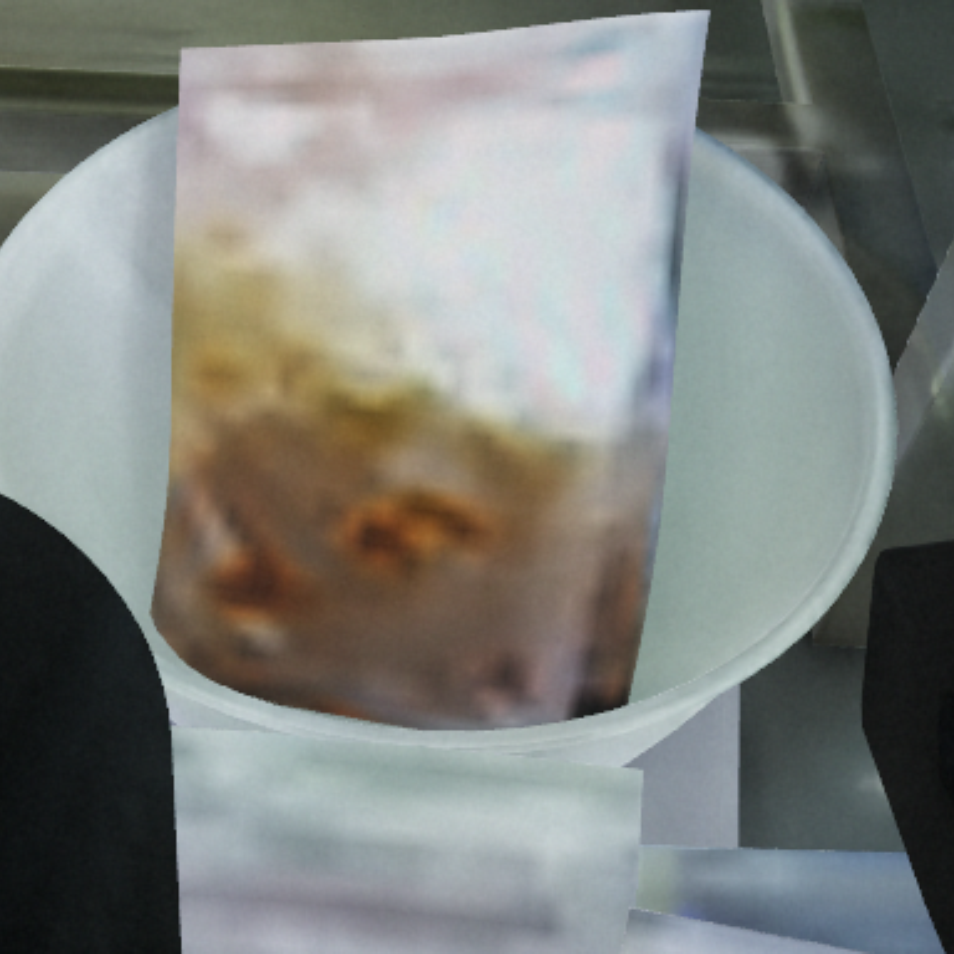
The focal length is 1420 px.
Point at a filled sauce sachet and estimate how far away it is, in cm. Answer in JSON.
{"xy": [421, 207], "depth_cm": 18.3}
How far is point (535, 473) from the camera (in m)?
0.187
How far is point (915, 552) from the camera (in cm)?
9.8
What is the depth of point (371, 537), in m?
0.189
